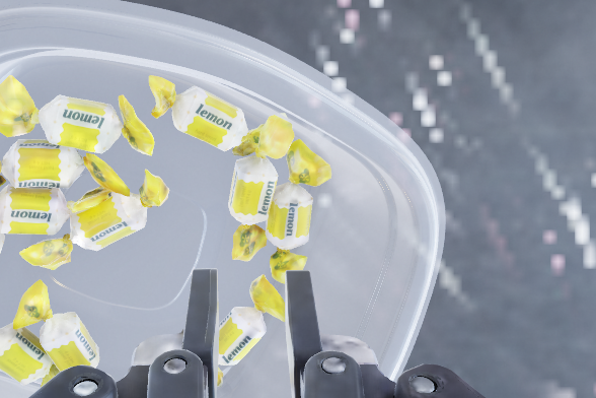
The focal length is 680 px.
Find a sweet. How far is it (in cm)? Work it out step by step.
Location: (258, 198)
Endpoints: (232, 181), (274, 192)
Span in pixels = sqrt((274 - 232)^2 + (192 - 181)^2) = 43 px
True span: about 1.5 cm
Depth = focal length * true span / span in pixels = 680 * 1.5 / 43 = 23.7 cm
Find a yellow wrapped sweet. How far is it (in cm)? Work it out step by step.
Location: (197, 112)
Endpoints: (151, 89), (258, 143)
Span in pixels = sqrt((258 - 151)^2 + (143 - 89)^2) = 120 px
True span: about 4.1 cm
Depth = focal length * true span / span in pixels = 680 * 4.1 / 120 = 23.2 cm
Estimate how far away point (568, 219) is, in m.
0.288
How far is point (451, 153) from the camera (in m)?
0.265
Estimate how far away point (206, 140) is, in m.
0.227
